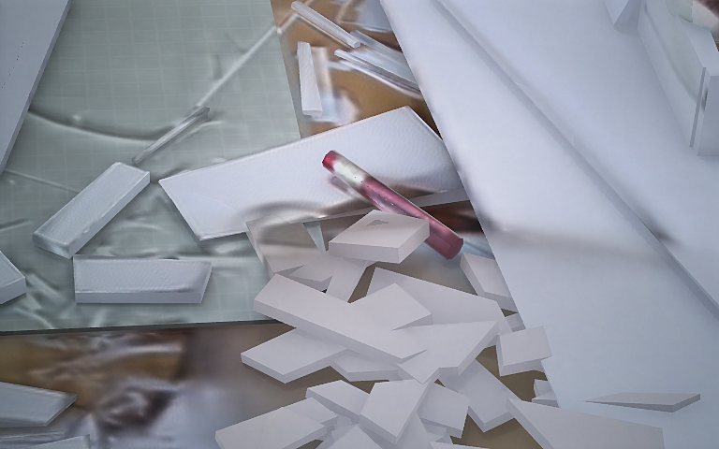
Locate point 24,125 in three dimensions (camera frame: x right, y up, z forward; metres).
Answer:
(-0.128, 0.038, 0.864)

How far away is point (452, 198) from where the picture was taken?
83.8cm

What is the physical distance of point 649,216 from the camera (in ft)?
2.63

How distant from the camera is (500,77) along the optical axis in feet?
2.90

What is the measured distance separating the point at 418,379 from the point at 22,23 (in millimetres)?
273

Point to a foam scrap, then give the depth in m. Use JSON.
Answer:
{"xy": [45, 408], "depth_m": 0.728}

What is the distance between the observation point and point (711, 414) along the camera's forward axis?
28.58 inches

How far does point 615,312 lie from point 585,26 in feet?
0.59

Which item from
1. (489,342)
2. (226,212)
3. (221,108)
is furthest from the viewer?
(221,108)

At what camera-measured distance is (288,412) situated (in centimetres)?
71.7

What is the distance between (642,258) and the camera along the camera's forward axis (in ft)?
2.60

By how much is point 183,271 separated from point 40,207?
6.9 cm

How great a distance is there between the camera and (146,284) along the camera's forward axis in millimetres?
778

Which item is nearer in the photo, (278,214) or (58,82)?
(278,214)

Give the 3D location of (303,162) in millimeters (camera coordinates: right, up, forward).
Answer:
(-21, 23, 847)

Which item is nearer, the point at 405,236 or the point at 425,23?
the point at 405,236

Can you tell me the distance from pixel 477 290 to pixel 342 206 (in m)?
0.07

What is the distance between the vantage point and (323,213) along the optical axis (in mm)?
821
